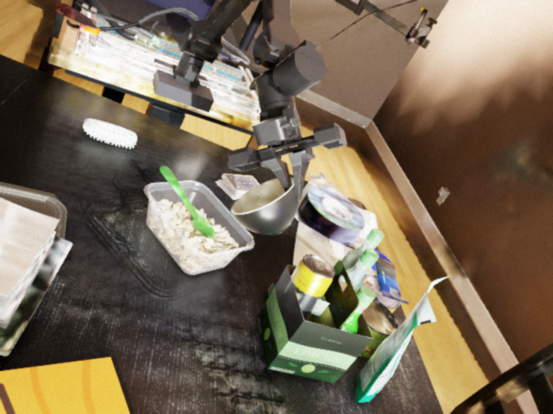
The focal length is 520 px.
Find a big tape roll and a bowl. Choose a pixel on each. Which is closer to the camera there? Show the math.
Big tape roll: pixel (330, 222), depth ≈ 113.2 cm
Bowl: pixel (270, 197), depth ≈ 88.8 cm
Depths: 88.8 < 113.2
Closer: bowl
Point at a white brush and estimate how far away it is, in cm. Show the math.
Position in the image: (117, 131)
Edge pixels: (83, 125), (136, 142)
Apparent size = √((136 - 83)² + (142 - 125)²) = 56 px
True size ≈ 10.7 cm
Depth = focal length · true size / apparent size = 520 · 10.7 / 56 = 99.4 cm
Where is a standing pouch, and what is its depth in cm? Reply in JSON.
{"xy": [395, 348], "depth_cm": 73.6}
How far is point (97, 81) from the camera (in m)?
1.260
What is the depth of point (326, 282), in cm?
75.0
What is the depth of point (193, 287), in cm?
82.5
